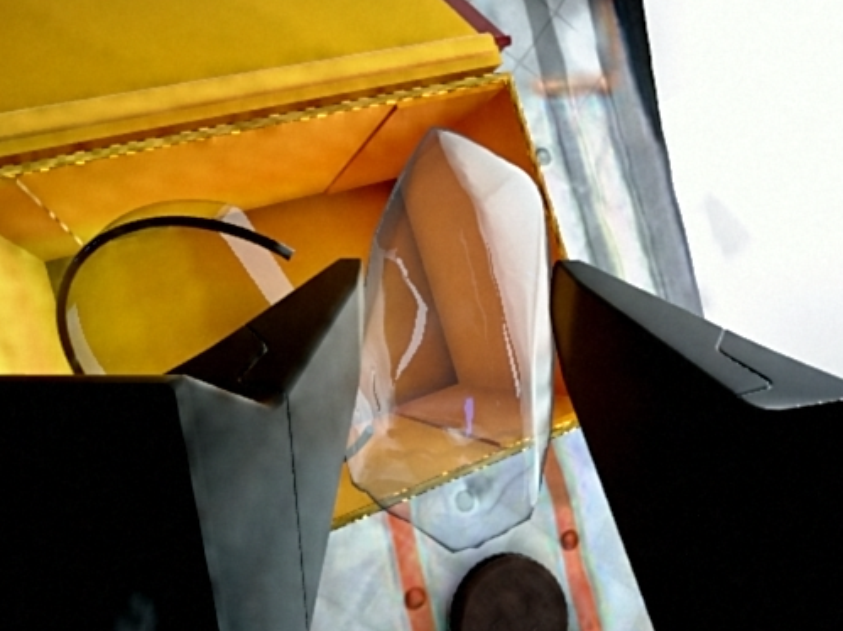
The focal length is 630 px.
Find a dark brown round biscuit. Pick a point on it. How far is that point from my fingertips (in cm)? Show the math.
Where the fingertips would meet: at (445, 287), depth: about 11.3 cm
Dark brown round biscuit: at (514, 609), depth: about 23.9 cm
Ahead = object depth - fingertip depth = 23.9 - 11.3 = 12.6 cm
Right of the fingertips: about 3.6 cm
Down from the fingertips: about 12.6 cm
Total distance = sqrt(ahead^2 + right^2 + down^2) = sqrt(12.6^2 + 3.6^2 + 12.6^2) = 18.2 cm
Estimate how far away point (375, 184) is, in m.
0.25
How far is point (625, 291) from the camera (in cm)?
9.1
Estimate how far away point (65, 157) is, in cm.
13.0
